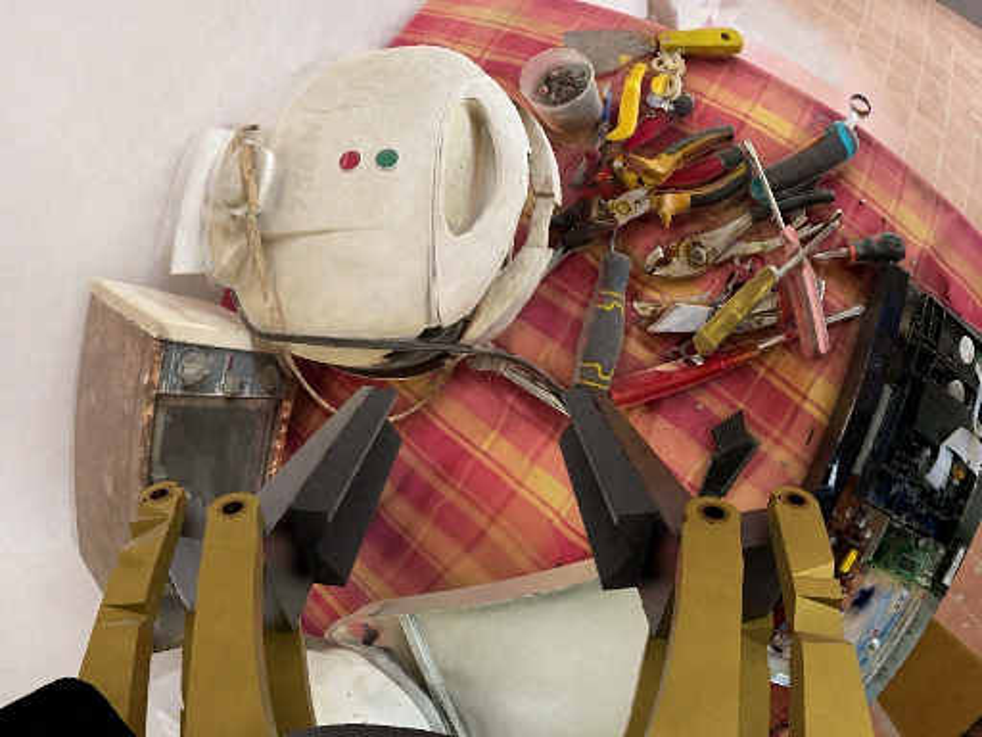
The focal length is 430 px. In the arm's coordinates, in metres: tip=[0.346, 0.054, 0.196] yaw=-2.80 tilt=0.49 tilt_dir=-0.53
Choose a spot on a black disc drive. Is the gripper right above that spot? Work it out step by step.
Black disc drive: at (946, 438)
Spot straight below the gripper: (570, 403)
Gap right in the picture ≈ 0.336 m
Gap up in the picture ≈ -0.040 m
Picture right, in the arm's axes = (cos(yaw), sin(yaw)) = (cos(-2.80), sin(-2.80)) = (-0.942, -0.335)
Picture up, in the arm's axes = (-sin(yaw), cos(yaw)) = (0.335, -0.942)
Move = gap right * picture right + gap up * picture up = 0.336 * (-0.942, -0.335) + (-0.040) * (0.335, -0.942) = (-0.330, -0.075) m
Goal = tip + move = (0.346, 0.054) + (-0.330, -0.075) = (0.016, -0.021) m
Length of the move = sqrt((-0.330)^2 + (-0.075)^2) = 0.338 m
Lined up (within 0.02 m)? 0.338 >= 0.02, so no
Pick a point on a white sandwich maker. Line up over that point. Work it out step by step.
White sandwich maker: at (346, 223)
Spot straight below the gripper: (570, 403)
Gap right in the picture ≈ -0.142 m
Gap up in the picture ≈ 0.132 m
Picture right, in the arm's axes = (cos(yaw), sin(yaw)) = (cos(-2.80), sin(-2.80)) = (-0.942, -0.335)
Picture up, in the arm's axes = (-sin(yaw), cos(yaw)) = (0.335, -0.942)
Move = gap right * picture right + gap up * picture up = -0.142 * (-0.942, -0.335) + 0.132 * (0.335, -0.942) = (0.178, -0.077) m
Goal = tip + move = (0.346, 0.054) + (0.178, -0.077) = (0.524, -0.023) m
Length of the move = sqrt(0.178^2 + (-0.077)^2) = 0.194 m
Lined up already (within 0.02 m)? 0.194 >= 0.02, so no
